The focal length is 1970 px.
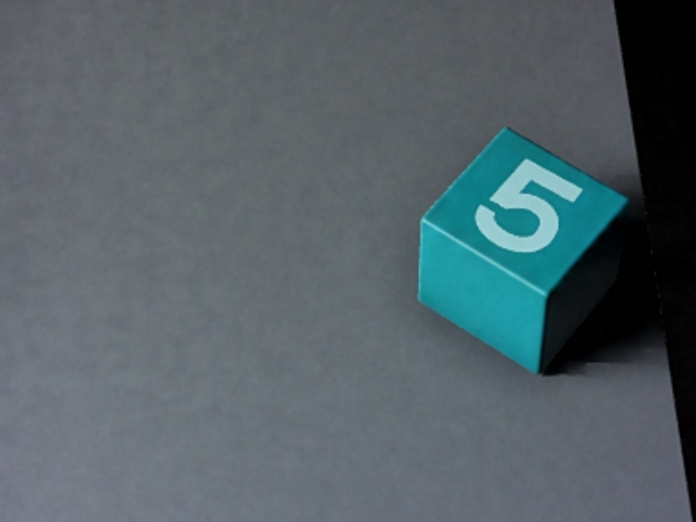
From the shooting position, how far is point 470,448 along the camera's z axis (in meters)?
0.386

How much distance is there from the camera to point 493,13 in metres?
0.447

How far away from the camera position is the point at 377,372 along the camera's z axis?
39.6 centimetres

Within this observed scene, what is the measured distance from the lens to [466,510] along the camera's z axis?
1.244ft

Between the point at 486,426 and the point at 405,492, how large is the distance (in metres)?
0.022

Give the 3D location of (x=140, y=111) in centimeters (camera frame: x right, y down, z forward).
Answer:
(-4.6, -3.3, 43.2)

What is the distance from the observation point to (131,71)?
43.9 cm

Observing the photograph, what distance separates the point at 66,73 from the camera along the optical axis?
438mm

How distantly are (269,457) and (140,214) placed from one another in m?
0.065

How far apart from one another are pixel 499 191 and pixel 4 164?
4.41 inches

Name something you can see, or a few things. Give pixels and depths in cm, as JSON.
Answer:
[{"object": "teal cube", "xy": [513, 240], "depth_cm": 37.6}]

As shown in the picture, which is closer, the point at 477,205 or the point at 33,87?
the point at 477,205

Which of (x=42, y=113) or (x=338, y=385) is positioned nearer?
(x=338, y=385)

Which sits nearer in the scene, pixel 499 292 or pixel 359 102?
pixel 499 292

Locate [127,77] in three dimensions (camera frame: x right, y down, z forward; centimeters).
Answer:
(-4.9, -4.1, 43.8)

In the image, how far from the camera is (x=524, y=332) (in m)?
0.385

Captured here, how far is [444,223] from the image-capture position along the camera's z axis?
379 millimetres

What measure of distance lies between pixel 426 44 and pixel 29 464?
0.434ft
